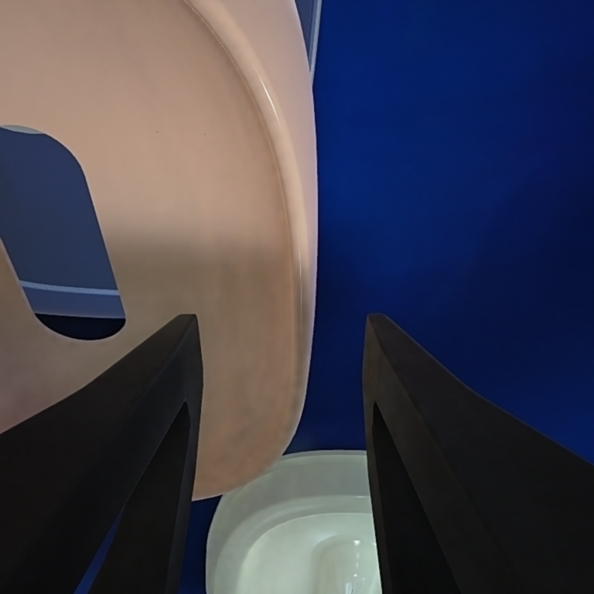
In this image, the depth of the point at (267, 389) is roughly thirteen centimetres.
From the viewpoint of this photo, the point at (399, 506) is nine centimetres away.
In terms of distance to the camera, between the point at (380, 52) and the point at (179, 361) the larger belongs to the point at (380, 52).
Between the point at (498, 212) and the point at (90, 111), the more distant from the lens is the point at (498, 212).
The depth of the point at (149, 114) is ten centimetres.
